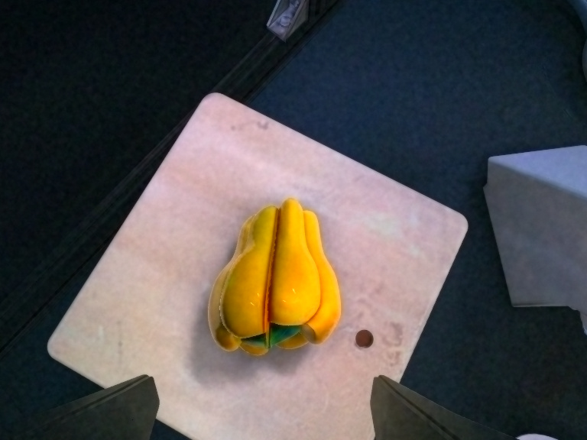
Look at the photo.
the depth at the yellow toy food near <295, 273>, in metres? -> 0.150 metres.
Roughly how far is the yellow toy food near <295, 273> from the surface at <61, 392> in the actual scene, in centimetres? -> 23.4 centimetres.
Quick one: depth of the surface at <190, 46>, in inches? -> 10.6 inches.
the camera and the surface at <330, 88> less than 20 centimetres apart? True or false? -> False.
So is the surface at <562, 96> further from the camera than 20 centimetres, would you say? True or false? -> True.
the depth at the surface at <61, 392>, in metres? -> 0.289 metres.
